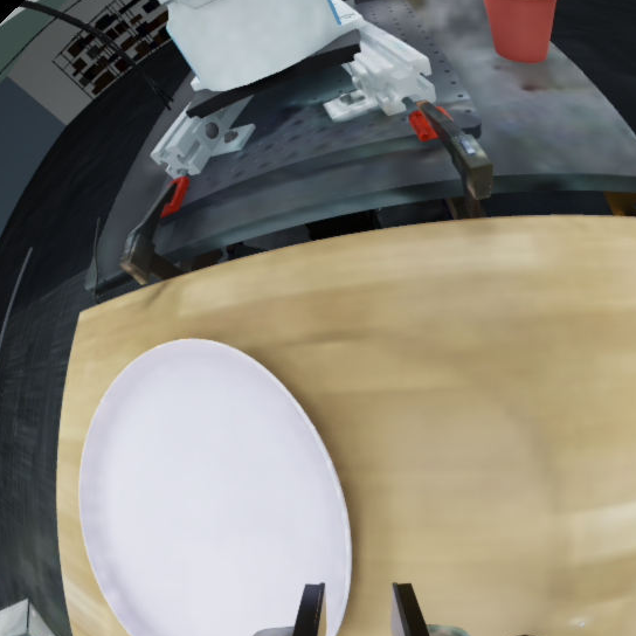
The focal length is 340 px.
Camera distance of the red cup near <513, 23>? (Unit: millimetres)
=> 198 millimetres.
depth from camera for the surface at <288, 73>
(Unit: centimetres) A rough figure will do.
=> 24 centimetres.
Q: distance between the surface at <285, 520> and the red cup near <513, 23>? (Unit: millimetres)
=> 444 millimetres.
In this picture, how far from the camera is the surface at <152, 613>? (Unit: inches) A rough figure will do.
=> 7 inches.
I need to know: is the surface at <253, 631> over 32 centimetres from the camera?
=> No.
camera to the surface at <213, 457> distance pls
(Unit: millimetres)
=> 194 millimetres.
